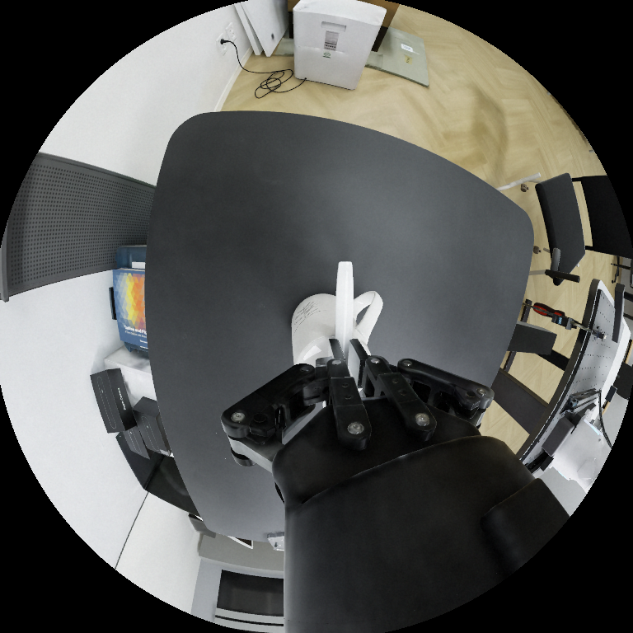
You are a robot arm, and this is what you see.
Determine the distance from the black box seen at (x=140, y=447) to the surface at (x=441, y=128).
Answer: 210.6cm
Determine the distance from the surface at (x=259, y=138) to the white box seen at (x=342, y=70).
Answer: 102.5cm
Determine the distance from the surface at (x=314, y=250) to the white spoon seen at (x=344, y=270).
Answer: 14.3cm
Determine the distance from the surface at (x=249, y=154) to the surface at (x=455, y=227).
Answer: 31.8cm
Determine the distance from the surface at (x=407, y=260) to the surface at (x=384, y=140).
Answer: 18.1cm
